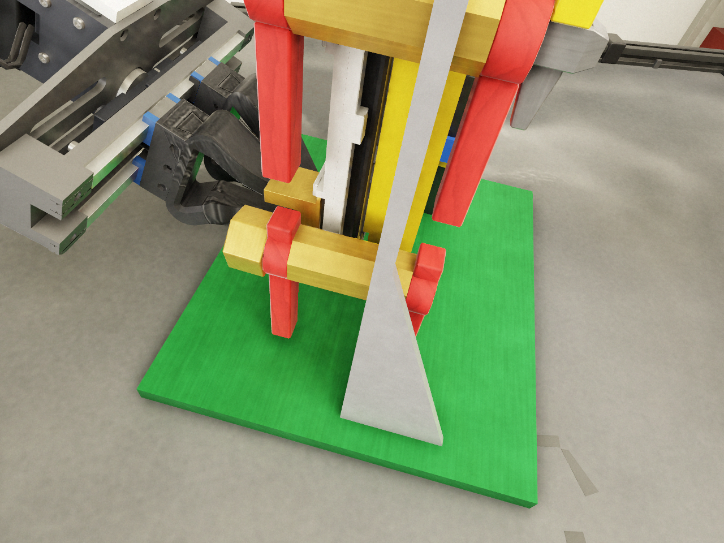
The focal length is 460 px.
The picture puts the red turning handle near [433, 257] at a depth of 150 mm.
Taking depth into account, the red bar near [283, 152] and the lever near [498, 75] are 59 mm apart.
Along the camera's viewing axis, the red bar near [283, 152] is 126 mm out.
